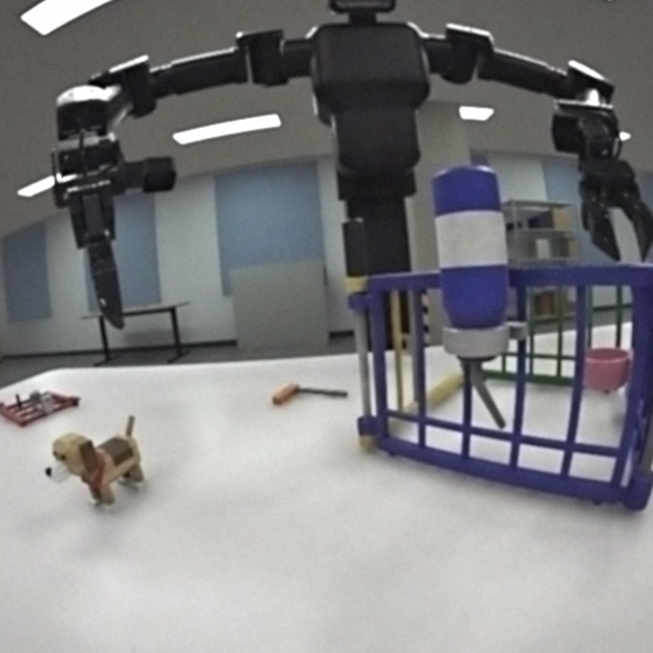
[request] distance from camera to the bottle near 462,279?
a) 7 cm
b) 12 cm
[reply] b) 12 cm
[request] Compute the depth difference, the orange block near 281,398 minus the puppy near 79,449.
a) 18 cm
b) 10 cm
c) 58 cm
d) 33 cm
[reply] a) 18 cm
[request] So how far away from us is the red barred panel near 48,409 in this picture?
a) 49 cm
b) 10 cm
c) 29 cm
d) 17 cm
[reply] c) 29 cm
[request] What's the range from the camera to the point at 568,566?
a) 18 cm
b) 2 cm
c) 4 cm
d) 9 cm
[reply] d) 9 cm
